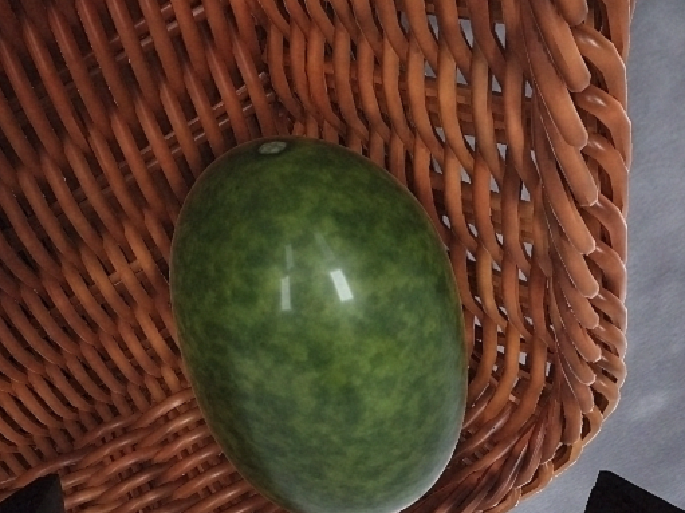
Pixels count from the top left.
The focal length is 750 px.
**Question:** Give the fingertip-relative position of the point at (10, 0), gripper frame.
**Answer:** left by 0.05 m; up by 0.06 m; forward by 0.05 m

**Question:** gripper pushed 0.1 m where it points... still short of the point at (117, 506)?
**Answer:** no

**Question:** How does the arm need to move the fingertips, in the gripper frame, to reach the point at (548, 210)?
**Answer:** right by 0.04 m; up by 0.03 m; forward by 0.04 m

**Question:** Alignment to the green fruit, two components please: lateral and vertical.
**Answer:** right by 0.01 m; up by 0.02 m

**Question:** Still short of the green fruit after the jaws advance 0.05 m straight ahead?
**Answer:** no

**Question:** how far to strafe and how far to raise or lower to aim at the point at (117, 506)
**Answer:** left by 0.05 m; down by 0.06 m

